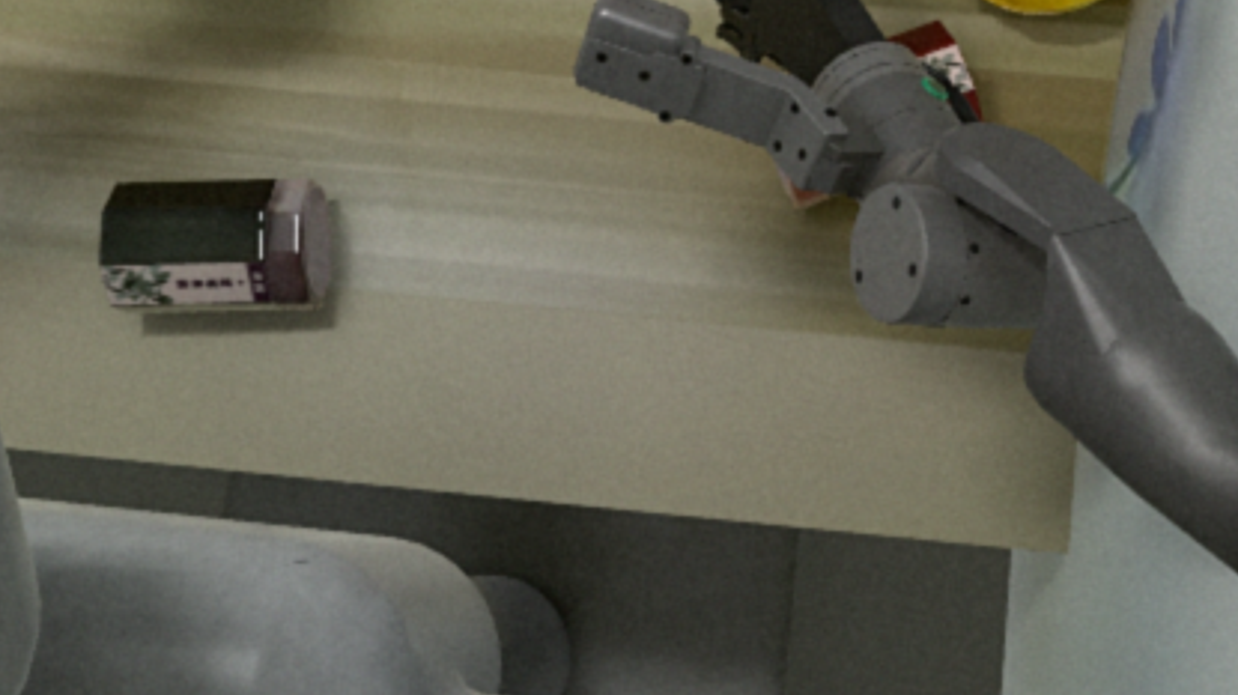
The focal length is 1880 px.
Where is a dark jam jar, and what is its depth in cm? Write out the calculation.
Position in the image: (186, 249)
Edges: (98, 248), (264, 243)
Size in pixels = sqrt((264 - 98)^2 + (248 - 243)^2) = 166 px
Actual size ≈ 9.1 cm
Depth = focal length * actual size / size in pixels = 1880 * 9.1 / 166 = 103.1 cm
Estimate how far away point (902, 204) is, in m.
0.76
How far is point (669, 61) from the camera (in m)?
0.80
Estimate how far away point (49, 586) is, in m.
0.49
